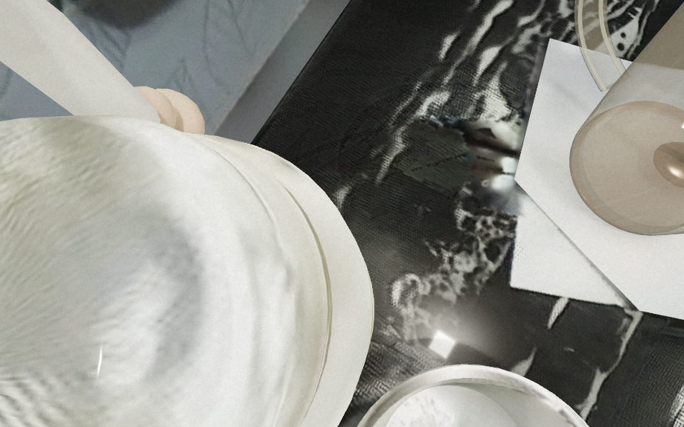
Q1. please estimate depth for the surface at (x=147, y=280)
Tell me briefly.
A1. 5.5 cm or so.

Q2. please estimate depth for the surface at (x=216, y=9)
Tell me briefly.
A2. 35.2 cm or so.

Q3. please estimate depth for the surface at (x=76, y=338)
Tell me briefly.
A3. 5.1 cm or so.

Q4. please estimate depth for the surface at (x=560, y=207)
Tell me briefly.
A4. 20.9 cm or so.

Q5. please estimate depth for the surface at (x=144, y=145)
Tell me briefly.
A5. 6.4 cm or so.

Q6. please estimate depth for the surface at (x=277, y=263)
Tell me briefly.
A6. 6.9 cm or so.

